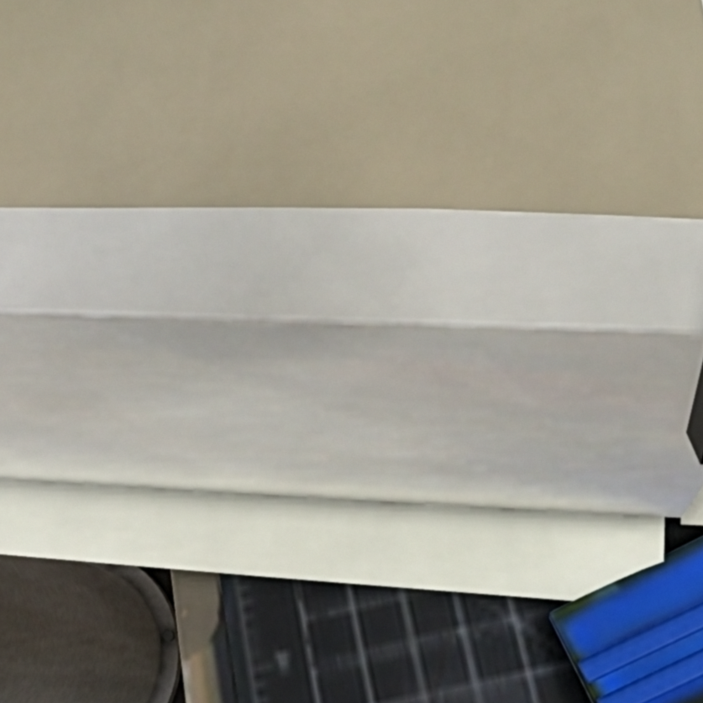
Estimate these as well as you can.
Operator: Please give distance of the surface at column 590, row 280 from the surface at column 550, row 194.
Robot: 1.2 centimeters
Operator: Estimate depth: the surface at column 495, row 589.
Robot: 19.1 centimeters
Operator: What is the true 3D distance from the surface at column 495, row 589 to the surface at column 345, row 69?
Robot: 10.7 centimeters
